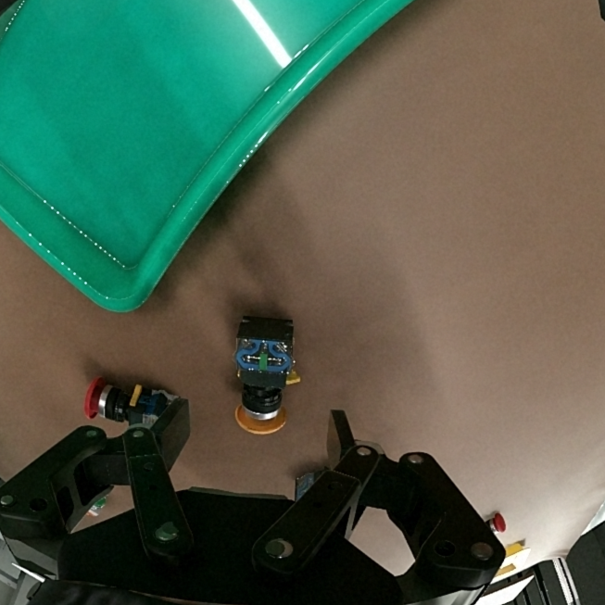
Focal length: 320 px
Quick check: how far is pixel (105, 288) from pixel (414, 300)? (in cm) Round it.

About 20 cm

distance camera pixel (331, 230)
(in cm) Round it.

About 19 cm

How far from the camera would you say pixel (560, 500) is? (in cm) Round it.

About 42 cm

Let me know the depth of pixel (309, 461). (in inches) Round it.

About 11 in

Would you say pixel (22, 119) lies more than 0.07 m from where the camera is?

Yes

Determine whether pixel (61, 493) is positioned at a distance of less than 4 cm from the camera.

No

